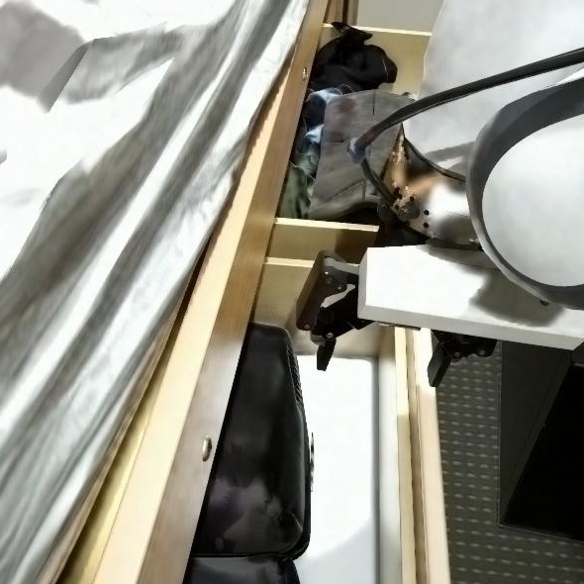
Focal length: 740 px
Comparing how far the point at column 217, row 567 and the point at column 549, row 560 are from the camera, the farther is the point at column 549, row 560.
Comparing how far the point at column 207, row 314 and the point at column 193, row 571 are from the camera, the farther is the point at column 193, row 571.
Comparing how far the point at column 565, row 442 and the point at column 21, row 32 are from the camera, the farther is the point at column 565, row 442.
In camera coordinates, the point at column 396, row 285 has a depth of sixteen inches.
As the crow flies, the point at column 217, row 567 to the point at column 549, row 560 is thirty-five inches.
